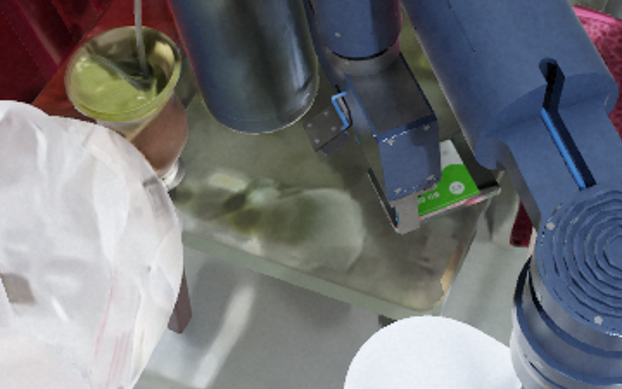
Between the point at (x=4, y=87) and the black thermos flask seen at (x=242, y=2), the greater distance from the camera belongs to the point at (x=4, y=87).
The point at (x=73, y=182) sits 579 mm from the camera.
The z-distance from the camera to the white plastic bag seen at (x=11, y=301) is 472 mm.
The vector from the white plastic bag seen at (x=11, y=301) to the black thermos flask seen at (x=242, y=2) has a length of 337 mm.
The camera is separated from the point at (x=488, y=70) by 404 mm.
